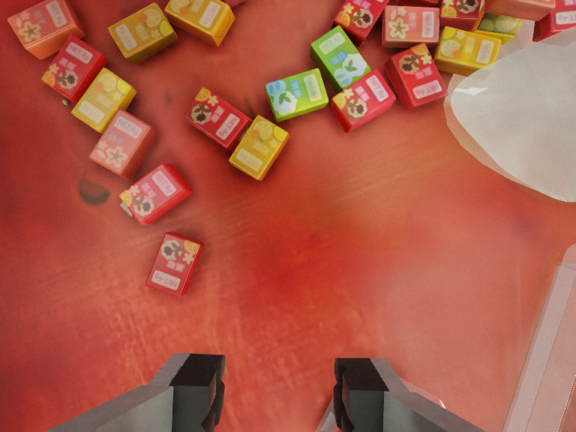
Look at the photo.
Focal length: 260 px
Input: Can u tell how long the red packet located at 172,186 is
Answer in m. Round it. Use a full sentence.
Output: Measured along its longest side, the red packet located at 172,186 is about 0.03 m.
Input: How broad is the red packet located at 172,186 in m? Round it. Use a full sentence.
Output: A grasp on the red packet located at 172,186 requires a jaw opening of about 0.02 m.
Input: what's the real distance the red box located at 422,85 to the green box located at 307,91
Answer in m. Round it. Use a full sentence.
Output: Between the red box located at 422,85 and the green box located at 307,91, the distance is 0.05 m.
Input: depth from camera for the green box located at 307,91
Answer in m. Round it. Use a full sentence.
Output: Measured from the camera, the green box located at 307,91 is 0.11 m away.
